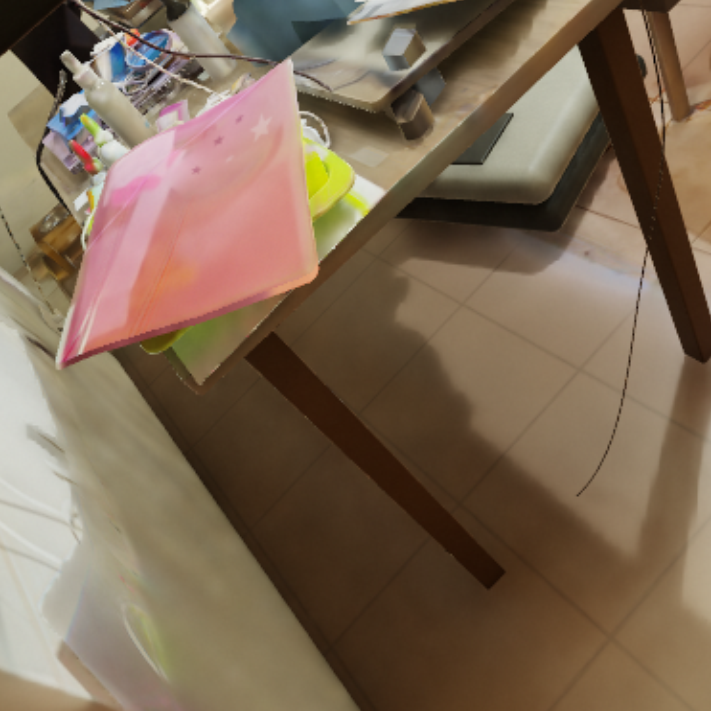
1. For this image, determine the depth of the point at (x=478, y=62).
about 64.4 centimetres
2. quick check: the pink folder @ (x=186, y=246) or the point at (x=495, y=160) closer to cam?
the pink folder @ (x=186, y=246)
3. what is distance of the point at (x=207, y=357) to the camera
about 58.7 centimetres
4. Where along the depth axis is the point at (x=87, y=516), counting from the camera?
about 86.4 centimetres
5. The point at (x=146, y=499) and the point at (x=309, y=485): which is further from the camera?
the point at (x=309, y=485)
